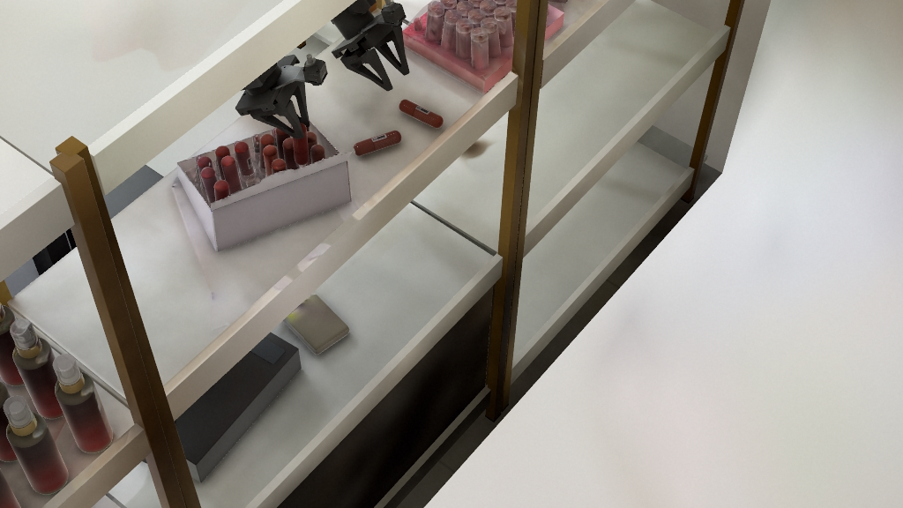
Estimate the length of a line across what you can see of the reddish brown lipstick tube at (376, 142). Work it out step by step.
Physical span ≈ 8.0 cm
Edge pixels: (353, 150), (401, 135)
Apparent span = √((401 − 353)² + (150 − 135)²) = 50 px
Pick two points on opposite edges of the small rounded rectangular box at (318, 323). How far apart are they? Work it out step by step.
Physical span ≈ 8.3 cm
Edge pixels: (301, 340), (333, 310)
Apparent span = √((333 − 301)² + (340 − 310)²) = 44 px
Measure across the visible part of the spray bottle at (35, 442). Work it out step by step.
Physical span ≈ 4.7 cm
Edge pixels: (15, 453), (51, 435)
Apparent span = √((51 − 15)² + (453 − 435)²) = 40 px
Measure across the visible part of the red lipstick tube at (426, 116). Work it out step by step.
Physical span ≈ 8.0 cm
Edge pixels: (399, 103), (442, 124)
Apparent span = √((442 − 399)² + (124 − 103)²) = 48 px
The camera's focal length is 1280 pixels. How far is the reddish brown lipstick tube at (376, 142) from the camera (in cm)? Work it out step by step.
Depth = focal length × physical span / apparent span = 1280 × 8.0 / 50 = 204.8 cm
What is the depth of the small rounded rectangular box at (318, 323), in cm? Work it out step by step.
Depth = focal length × physical span / apparent span = 1280 × 8.3 / 44 = 241.5 cm
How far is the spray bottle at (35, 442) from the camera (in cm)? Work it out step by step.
Depth = focal length × physical span / apparent span = 1280 × 4.7 / 40 = 150.4 cm
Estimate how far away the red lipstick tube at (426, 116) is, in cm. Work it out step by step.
Depth = focal length × physical span / apparent span = 1280 × 8.0 / 48 = 213.3 cm
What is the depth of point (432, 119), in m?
2.03
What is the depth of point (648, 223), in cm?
310.4
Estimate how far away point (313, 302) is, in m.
2.38
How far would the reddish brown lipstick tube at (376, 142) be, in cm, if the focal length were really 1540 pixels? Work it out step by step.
Depth = focal length × physical span / apparent span = 1540 × 8.0 / 50 = 246.4 cm
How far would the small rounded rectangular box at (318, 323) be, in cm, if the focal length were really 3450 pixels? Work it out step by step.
Depth = focal length × physical span / apparent span = 3450 × 8.3 / 44 = 650.8 cm
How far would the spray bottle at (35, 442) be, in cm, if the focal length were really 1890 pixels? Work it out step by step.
Depth = focal length × physical span / apparent span = 1890 × 4.7 / 40 = 222.1 cm
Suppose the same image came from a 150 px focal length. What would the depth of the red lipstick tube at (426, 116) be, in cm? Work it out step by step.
Depth = focal length × physical span / apparent span = 150 × 8.0 / 48 = 25.0 cm
